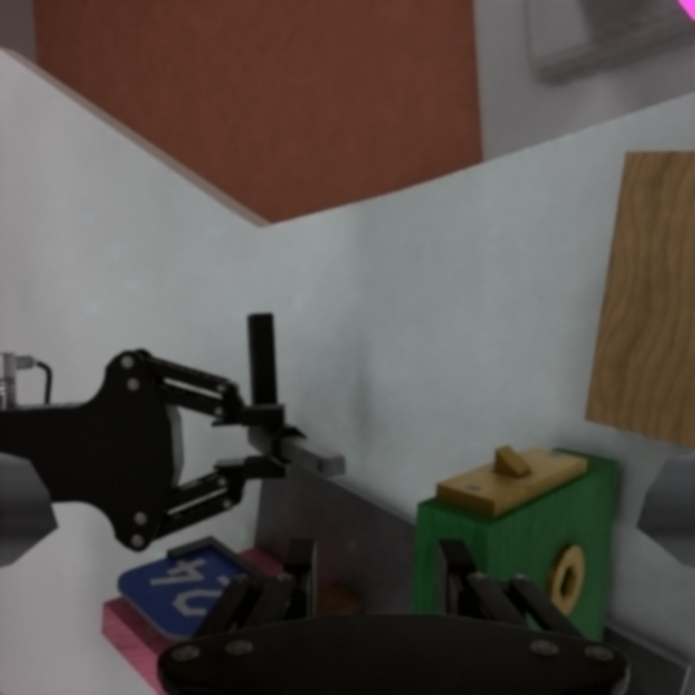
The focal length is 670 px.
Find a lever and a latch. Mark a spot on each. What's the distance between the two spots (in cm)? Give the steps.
Lever: pixel (264, 441), depth ≈ 29.9 cm
Latch: pixel (507, 457), depth ≈ 26.1 cm
Offset in the image plane ≈ 10.0 cm
Depth offset = 29.9 − 26.1 = 3.8 cm
Total distance = √(offset in the image plane² + depth offset²) = √(10.0² + 3.8²) = 10.7 cm
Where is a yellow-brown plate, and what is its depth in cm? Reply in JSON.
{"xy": [475, 486], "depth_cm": 24.5}
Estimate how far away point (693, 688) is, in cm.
30.5
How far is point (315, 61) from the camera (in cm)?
146.6
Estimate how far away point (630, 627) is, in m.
0.32
